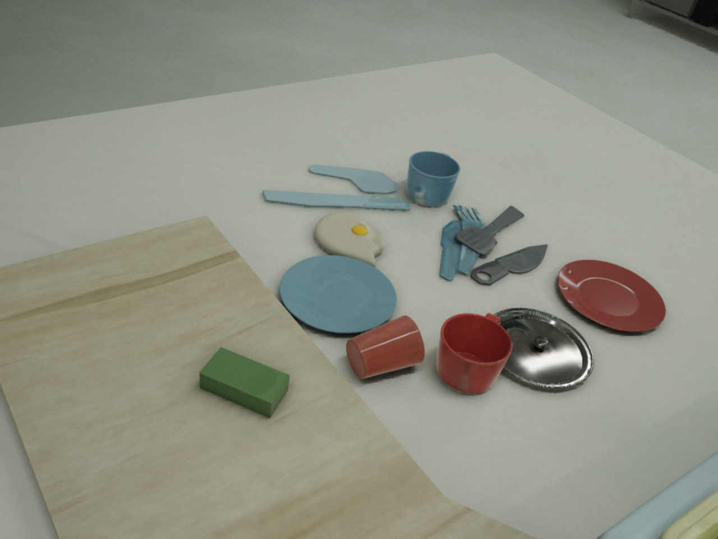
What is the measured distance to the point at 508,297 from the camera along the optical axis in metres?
0.648

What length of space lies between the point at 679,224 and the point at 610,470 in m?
0.405

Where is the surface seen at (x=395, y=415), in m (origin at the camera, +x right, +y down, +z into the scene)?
(0.027, 0.110, 0.517)

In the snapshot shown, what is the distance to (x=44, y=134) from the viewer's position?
0.762 metres

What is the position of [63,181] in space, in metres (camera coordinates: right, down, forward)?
(-0.302, -0.090, 0.696)

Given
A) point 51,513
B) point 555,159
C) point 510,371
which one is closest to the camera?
point 51,513

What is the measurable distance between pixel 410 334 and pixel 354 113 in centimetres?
46.1

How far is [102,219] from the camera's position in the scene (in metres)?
0.656

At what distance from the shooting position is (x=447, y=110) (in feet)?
3.150

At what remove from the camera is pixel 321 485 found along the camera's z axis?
0.447 m

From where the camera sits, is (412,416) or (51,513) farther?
(412,416)

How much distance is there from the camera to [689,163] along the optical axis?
93.7 centimetres

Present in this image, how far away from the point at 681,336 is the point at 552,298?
0.401 ft

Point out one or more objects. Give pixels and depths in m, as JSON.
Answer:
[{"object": "red cup", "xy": [367, 352], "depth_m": 0.521}, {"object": "red plate", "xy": [608, 303], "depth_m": 0.658}, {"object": "gray spatula", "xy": [479, 237], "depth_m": 0.710}, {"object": "blue mug", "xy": [424, 167], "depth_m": 0.777}, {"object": "light blue utensil", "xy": [360, 180], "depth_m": 0.773}, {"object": "gray knife", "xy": [521, 260], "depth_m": 0.694}]

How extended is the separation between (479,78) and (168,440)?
806 millimetres

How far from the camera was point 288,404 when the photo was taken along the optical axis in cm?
49.6

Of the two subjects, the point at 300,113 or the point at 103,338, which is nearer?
the point at 103,338

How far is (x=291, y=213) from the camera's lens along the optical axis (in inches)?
27.91
